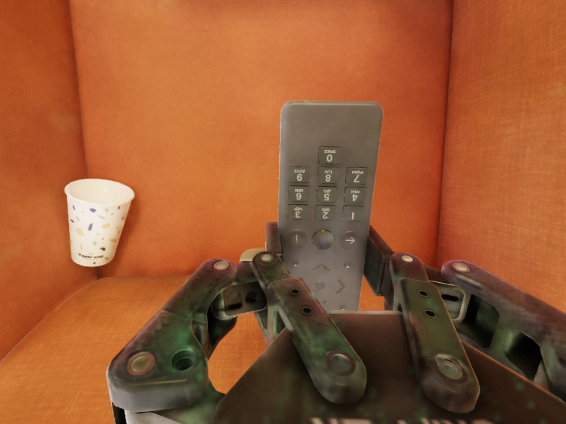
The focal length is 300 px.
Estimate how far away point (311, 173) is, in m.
0.14
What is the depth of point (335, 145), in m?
0.14
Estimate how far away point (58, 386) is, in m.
0.29
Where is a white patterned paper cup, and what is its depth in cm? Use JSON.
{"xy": [103, 218], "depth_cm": 40.4}
